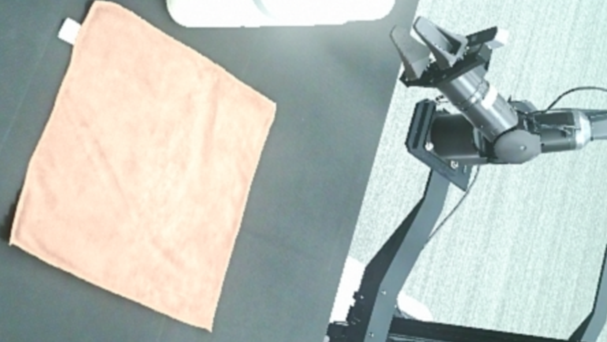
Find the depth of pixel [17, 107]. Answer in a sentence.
Pixel [17, 107] sits about 1.20 metres away.
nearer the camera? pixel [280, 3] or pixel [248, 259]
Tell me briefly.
Pixel [280, 3], it seems.
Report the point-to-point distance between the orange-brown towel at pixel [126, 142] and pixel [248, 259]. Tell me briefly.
Close to 0.26 metres.
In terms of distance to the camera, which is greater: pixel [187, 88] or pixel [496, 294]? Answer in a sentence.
Pixel [496, 294] is farther.
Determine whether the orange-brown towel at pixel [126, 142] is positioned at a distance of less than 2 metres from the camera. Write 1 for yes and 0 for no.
1
